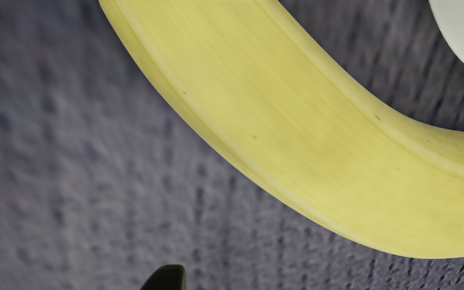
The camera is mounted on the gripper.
In which direction and by how much should the end effector translate sideways to align with the spot at pixel (281, 173)?
Answer: 0.8 centimetres right.
Which way must you shift to be aligned with the spot at pixel (179, 245): left or right?
Answer: Left for the spot at pixel (179, 245).
gripper pushed 0.9 centimetres where it points... still short of the spot at pixel (281, 173)? Reply YES or NO.
Answer: YES
Please report the distance between the fingertips and the spot at pixel (215, 130).
Answer: It measures 3.1 centimetres.
Along the tool's pointing axis, how far past the tip is the spot at pixel (179, 245)?
Answer: The spot at pixel (179, 245) is 4.4 centimetres ahead.
